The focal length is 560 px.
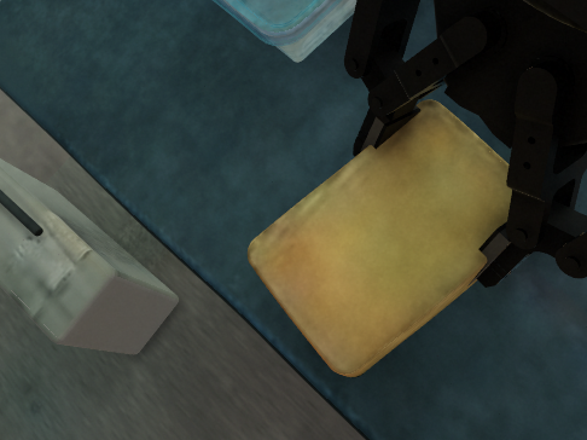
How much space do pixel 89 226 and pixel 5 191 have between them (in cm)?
19.1

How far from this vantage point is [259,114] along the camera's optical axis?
362mm

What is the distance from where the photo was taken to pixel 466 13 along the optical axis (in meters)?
0.182

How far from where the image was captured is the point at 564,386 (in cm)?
28.3

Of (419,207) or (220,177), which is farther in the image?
(220,177)

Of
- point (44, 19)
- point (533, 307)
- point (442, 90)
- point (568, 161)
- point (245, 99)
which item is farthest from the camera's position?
point (44, 19)

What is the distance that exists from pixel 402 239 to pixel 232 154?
16.1 centimetres

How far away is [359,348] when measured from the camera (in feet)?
0.721

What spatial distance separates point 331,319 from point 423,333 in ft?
0.318

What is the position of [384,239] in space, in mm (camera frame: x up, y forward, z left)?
(-8, 230, -37)

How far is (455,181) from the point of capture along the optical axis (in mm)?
231

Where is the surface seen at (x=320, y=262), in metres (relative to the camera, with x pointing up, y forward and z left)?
(-0.018, 0.233, -0.011)

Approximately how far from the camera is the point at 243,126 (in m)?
0.361

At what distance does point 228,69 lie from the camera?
1.236 ft

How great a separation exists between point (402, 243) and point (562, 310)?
119 millimetres

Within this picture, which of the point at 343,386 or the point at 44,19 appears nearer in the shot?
the point at 343,386

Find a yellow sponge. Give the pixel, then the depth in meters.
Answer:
(388, 270), 0.226 meters

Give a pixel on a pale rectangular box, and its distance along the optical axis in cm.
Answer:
(27, 252), 87.9 cm

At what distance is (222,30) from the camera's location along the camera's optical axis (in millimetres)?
387
